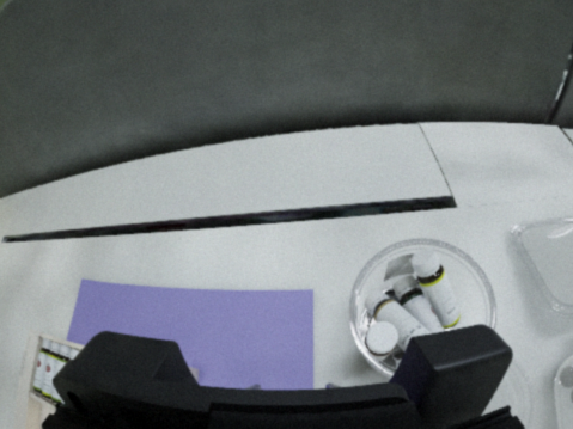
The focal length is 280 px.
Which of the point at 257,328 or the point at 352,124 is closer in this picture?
the point at 257,328

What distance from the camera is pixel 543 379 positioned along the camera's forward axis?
0.537 feet

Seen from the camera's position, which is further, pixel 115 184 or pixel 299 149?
pixel 115 184

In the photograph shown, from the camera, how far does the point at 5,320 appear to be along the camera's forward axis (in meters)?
0.31

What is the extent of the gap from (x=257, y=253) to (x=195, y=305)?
9.1cm

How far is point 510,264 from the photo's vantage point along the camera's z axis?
0.25m

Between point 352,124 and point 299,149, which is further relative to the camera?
point 352,124

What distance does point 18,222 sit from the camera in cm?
46.3

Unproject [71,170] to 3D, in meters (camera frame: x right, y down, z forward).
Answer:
(-0.519, -0.106, 0.538)

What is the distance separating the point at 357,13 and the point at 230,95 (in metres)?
0.23

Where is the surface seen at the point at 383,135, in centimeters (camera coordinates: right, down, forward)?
(14.6, -11.9, 39.9)

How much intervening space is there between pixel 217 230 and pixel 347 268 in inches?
6.52

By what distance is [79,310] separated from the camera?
0.988 ft

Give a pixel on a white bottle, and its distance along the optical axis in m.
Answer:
(449, 316), 0.203 m

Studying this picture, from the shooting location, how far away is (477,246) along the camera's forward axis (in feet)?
0.88

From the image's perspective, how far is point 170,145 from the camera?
49.5cm

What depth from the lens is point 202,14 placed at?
0.997ft

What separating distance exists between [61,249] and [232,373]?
14.92 inches
